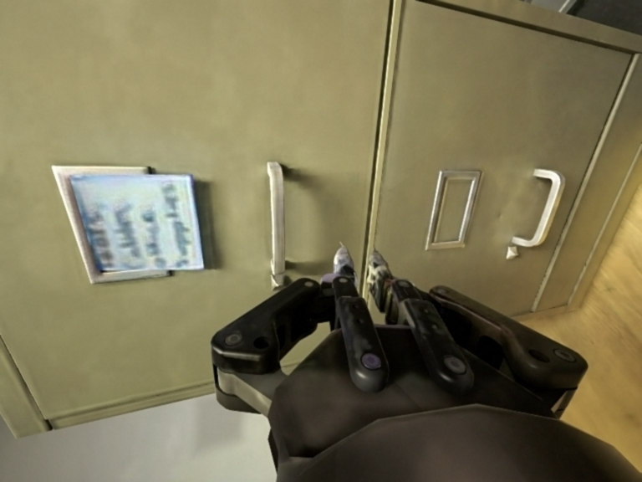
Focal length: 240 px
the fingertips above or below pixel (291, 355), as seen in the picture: above
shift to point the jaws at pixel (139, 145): left by 6.1 in / up by 3.0 in
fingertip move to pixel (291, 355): left by 2.4 in / down by 5.7 in / forward by 1.7 in
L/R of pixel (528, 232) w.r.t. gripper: right
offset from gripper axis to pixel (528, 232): right by 10.0 in / down by 1.1 in
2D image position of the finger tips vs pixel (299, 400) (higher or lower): higher
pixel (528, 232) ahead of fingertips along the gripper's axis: 5.4 in
